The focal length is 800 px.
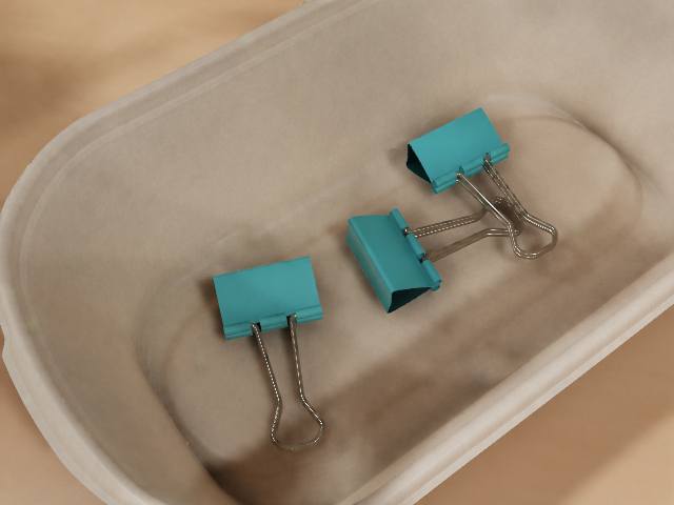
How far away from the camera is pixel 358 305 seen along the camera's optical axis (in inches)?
8.31

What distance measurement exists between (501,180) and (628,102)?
0.045 meters

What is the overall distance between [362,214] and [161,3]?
11.8cm

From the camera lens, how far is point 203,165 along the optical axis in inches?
8.08

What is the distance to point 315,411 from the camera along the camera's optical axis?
0.628ft

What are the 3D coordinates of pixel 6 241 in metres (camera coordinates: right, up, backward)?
(-0.068, 0.002, -0.164)

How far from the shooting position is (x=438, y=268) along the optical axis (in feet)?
0.710

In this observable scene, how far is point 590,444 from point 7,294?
0.136m

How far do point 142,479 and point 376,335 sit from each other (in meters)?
0.079

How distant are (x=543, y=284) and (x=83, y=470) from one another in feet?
0.420

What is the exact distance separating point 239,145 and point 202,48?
7.7 cm

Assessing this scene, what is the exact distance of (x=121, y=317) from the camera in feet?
0.662

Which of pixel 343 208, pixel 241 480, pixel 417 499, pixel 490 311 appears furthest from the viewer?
pixel 343 208

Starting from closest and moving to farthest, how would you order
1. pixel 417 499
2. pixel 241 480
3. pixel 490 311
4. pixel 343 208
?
1. pixel 417 499
2. pixel 241 480
3. pixel 490 311
4. pixel 343 208

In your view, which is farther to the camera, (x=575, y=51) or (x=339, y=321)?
(x=575, y=51)

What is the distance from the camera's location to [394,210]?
0.218 metres

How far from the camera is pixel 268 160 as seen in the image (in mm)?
216

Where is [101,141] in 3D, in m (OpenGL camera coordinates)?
(-0.055, 0.026, -0.185)

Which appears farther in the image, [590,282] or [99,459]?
[590,282]

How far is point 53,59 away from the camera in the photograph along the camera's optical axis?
270mm

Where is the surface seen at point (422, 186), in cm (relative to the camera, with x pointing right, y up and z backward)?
(2.5, 1.9, -23.2)

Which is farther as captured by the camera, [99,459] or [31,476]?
[31,476]

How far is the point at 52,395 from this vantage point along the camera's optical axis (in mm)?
145
